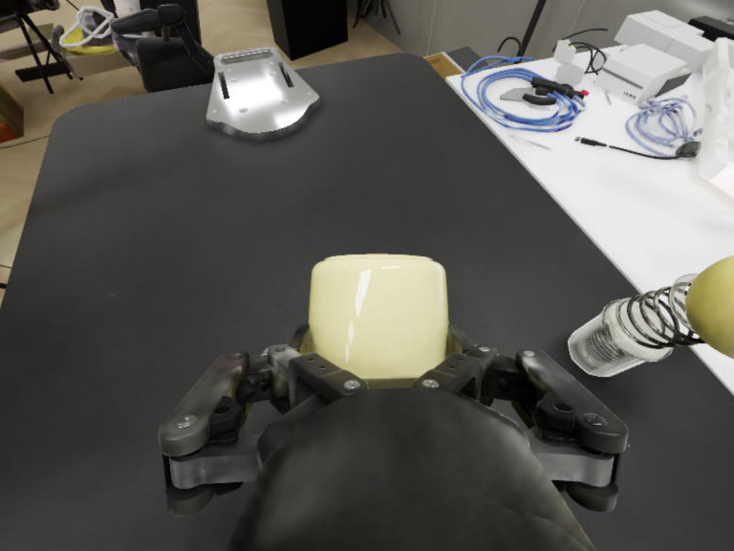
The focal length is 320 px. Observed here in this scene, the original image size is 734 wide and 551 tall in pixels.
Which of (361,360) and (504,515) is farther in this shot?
(361,360)

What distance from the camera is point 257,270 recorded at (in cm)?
38.6

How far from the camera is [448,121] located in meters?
0.554

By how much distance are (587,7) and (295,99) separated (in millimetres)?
1386

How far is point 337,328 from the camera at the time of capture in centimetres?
16.9

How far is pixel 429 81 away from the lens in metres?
0.622

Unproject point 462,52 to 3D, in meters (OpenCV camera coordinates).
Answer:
(0.337, -0.794, 1.149)

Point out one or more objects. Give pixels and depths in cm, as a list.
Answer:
- lavender cable coil (652, 106): 58.0 cm
- metal plate (261, 79): 58.4 cm
- blue cable coil (562, 99): 61.8 cm

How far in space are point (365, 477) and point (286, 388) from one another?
10.8 cm

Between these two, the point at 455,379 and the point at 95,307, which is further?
the point at 95,307

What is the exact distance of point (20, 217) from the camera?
1.398 meters

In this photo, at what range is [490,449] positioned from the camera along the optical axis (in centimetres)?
6.1

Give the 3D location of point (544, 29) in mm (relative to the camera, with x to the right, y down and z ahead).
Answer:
(766, -1066, 1403)

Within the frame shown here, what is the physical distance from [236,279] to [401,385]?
308mm

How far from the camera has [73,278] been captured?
0.377 m

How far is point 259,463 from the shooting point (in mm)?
93

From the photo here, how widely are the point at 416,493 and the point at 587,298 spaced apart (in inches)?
15.98

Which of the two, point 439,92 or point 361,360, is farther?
point 439,92
